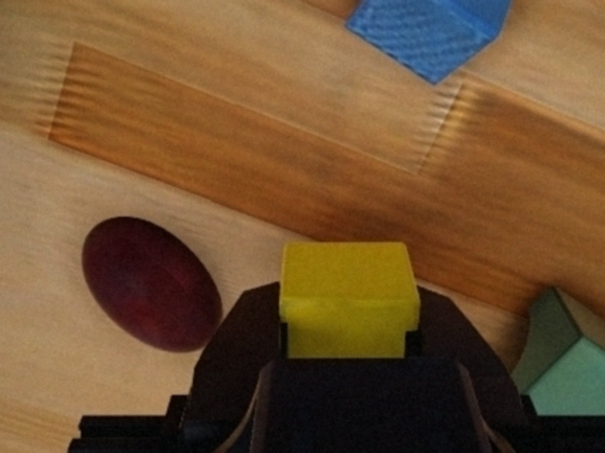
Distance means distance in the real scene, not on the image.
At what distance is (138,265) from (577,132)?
5.00 inches

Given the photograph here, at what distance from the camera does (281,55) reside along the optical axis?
0.630ft

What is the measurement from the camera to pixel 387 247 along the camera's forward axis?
0.561 ft

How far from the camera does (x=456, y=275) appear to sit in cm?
21.9

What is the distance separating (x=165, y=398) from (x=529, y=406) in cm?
13.9

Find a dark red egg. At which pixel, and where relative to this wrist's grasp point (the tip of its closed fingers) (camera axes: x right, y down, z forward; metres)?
(133, 259), offset (-0.057, -0.015, 0.032)

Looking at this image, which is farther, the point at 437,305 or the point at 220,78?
the point at 220,78

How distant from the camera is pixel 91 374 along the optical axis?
0.235 meters

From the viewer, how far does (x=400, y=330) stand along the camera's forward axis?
15.1 centimetres

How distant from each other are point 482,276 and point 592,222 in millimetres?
35

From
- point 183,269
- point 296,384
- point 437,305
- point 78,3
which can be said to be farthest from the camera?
point 183,269

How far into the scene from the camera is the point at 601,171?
204 mm

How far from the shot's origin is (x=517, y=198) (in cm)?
20.8

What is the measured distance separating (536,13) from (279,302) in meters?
0.102

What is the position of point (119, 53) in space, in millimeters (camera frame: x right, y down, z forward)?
(-48, -45, 192)

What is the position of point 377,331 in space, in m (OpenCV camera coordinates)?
(0.016, 0.022, 0.152)

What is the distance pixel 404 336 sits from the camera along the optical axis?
0.152 meters

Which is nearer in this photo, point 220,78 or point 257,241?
point 220,78
